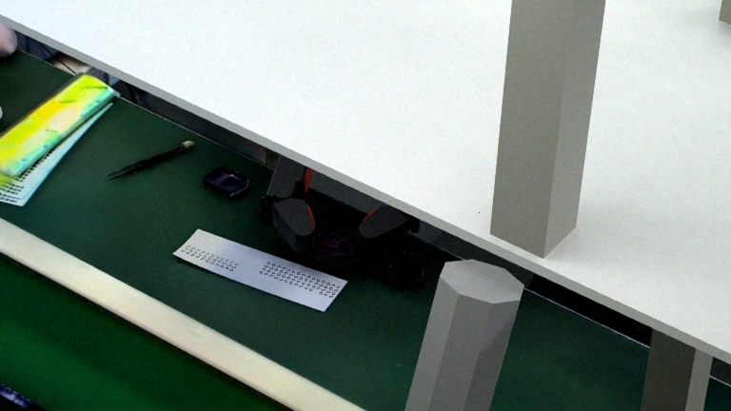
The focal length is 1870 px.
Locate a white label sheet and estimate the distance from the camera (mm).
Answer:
(246, 271), 2134 mm

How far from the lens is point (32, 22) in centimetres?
136.2

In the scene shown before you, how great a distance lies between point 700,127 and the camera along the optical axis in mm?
1286

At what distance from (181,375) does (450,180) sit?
84.4cm

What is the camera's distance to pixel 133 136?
7.651 ft

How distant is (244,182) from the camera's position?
2.258 meters

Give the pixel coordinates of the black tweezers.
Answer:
(151, 158)

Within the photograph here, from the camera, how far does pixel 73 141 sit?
2317 mm

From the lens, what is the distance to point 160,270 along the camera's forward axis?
213.4 centimetres

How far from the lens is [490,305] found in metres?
1.150

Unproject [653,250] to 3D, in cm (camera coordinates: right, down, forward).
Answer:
(18.2, 2.9, 118.1)

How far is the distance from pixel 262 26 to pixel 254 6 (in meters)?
0.028

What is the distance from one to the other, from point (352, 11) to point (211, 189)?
0.893 meters

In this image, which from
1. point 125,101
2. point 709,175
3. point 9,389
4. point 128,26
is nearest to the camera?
point 709,175

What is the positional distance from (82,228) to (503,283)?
1094 mm

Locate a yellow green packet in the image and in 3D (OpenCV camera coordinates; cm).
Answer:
(60, 106), at (-38.4, -12.5, 235.3)

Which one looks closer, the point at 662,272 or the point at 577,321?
the point at 662,272

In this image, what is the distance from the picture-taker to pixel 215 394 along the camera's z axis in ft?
6.526

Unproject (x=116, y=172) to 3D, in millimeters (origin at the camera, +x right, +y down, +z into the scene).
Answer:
(-301, -40, 2258)

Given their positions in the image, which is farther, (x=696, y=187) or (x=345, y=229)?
(x=345, y=229)
